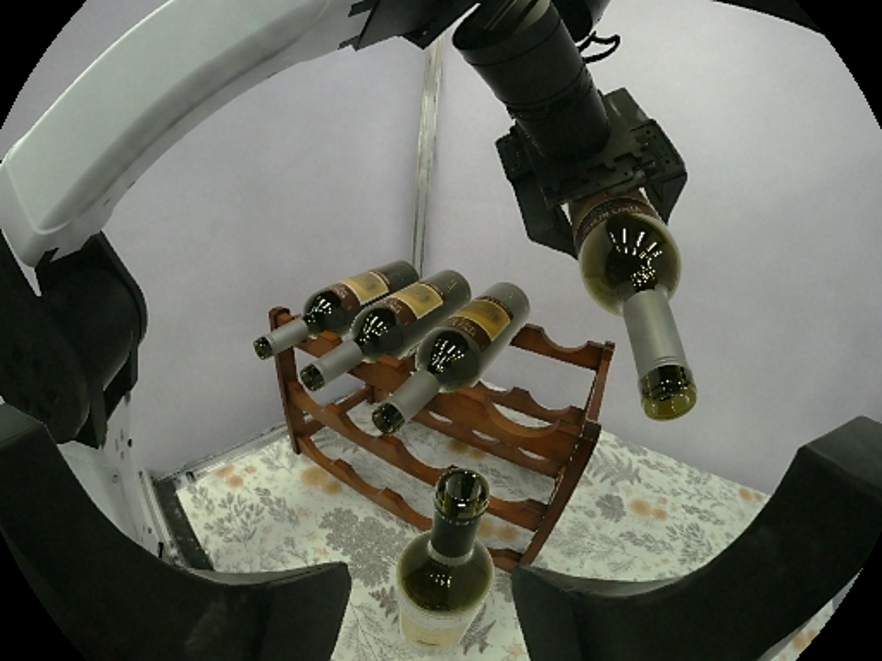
Should the end effector go left or right so it's aligned with the brown wooden wine rack near (579,429)?
Right.
Please tell me if, in the camera image, the end effector must shift up or down to be aimed at the green wine bottle near (443,579).
Down.
In the approach direction, what's the distance between the fingertips and the brown wooden wine rack near (579,429)?
15.9 cm.
Teleop check: in the wrist view, should I jog up or down to line up with the spot at pixel (565,157), and how far?
Up by 17.4 cm.
In the gripper's frame, what is the left/right and up/down move toward the spot at pixel (255,556)?
Left by 24.8 cm, down by 26.5 cm.
